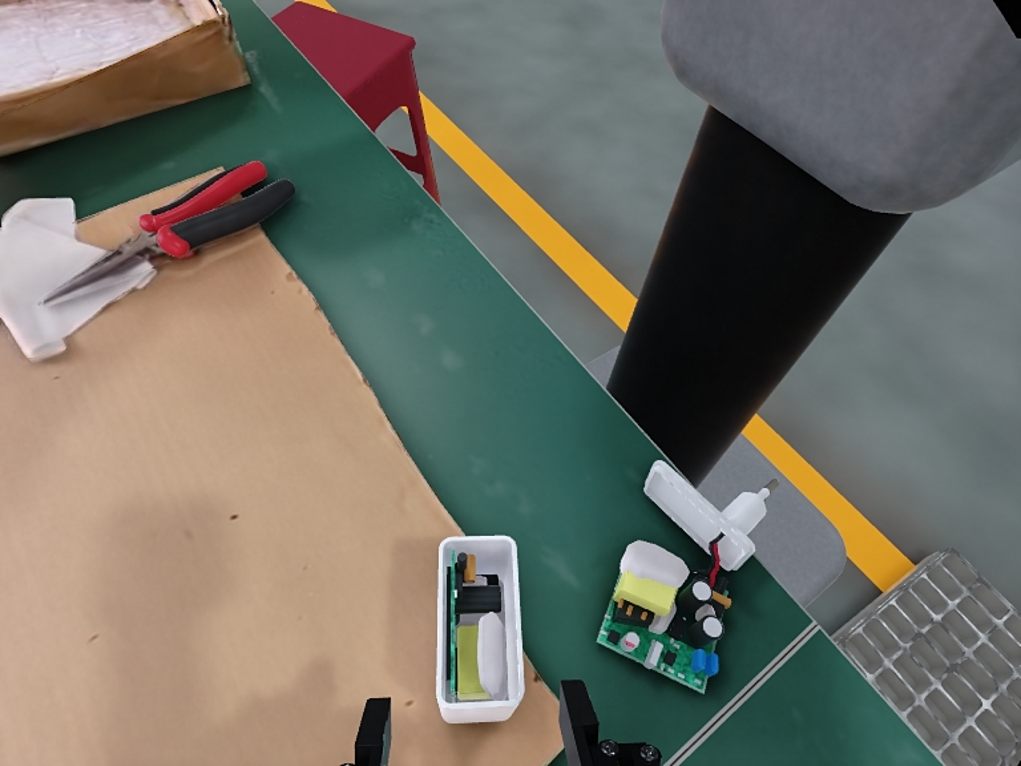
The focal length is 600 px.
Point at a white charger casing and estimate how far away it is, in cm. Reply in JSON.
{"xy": [468, 641], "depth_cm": 22.8}
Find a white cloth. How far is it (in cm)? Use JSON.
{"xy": [28, 250], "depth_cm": 37.2}
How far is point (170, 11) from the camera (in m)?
0.544
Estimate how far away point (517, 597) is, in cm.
22.3
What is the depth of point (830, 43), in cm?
24.0
